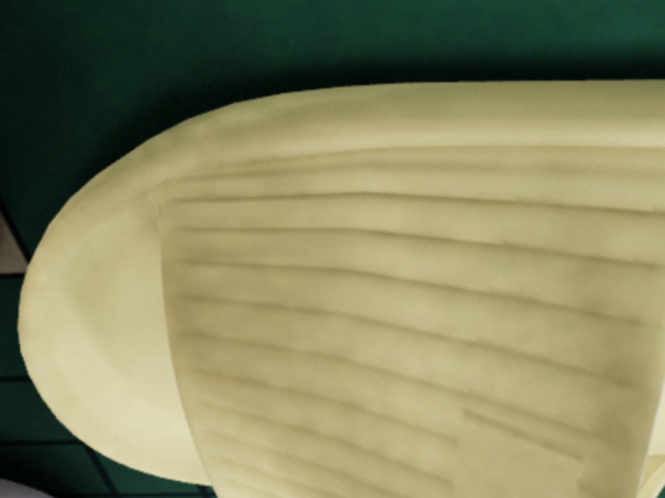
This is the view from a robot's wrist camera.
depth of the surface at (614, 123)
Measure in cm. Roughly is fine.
11

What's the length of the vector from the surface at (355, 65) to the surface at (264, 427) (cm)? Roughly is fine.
7

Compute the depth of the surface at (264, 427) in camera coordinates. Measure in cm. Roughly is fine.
12

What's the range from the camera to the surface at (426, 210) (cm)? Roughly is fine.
11

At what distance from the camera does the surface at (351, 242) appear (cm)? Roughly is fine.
11

